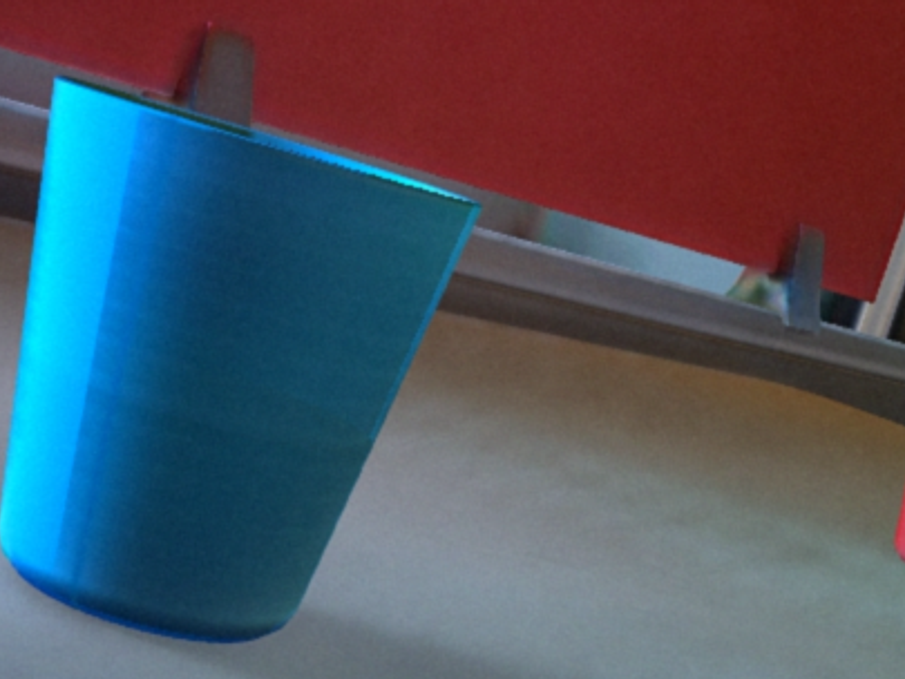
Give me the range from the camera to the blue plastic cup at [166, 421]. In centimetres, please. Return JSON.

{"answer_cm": 29.3}

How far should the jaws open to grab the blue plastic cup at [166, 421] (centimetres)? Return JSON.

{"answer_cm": 6.2}

